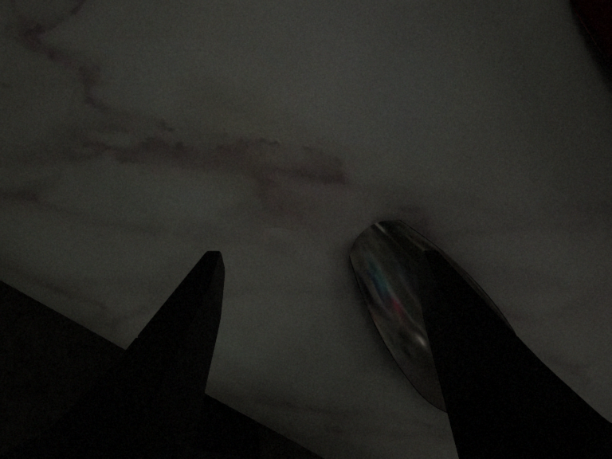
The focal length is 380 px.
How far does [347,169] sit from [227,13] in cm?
16.9

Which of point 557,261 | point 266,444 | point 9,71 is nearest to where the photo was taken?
point 9,71

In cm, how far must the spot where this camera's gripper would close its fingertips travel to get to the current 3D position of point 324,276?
24.2

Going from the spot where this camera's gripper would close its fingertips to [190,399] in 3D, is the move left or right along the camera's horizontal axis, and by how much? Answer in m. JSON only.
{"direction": "left", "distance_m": 0.034}

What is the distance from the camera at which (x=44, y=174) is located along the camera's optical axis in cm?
33.1

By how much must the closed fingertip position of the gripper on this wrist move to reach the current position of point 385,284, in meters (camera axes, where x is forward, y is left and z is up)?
(0.238, -0.069, -0.041)

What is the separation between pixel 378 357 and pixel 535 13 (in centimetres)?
34.9

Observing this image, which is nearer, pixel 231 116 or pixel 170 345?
pixel 170 345

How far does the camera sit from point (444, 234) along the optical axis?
36.3cm

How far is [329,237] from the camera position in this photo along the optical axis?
0.355 m

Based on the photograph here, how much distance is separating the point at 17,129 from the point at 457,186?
1.288 ft

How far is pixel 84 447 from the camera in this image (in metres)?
0.064

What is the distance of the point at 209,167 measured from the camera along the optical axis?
341 millimetres

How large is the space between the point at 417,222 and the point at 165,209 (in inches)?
9.13

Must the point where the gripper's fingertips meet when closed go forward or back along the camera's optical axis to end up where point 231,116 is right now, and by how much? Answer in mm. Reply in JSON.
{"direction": "forward", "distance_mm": 218}

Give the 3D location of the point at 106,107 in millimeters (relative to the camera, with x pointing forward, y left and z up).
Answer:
(329, 172, 105)

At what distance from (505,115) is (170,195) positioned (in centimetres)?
31.6

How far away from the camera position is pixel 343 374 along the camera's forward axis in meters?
0.370

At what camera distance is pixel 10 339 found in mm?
1050

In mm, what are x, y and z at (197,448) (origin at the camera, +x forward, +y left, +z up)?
(371, 106, -212)

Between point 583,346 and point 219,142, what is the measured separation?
0.409 meters

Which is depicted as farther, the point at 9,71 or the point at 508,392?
the point at 9,71

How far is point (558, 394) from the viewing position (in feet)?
0.249

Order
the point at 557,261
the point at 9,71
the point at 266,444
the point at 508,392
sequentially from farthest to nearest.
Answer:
the point at 266,444 → the point at 557,261 → the point at 9,71 → the point at 508,392

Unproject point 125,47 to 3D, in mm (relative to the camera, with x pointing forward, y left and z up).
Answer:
(326, 154, 155)

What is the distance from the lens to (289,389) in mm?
368

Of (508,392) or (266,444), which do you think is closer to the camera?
(508,392)
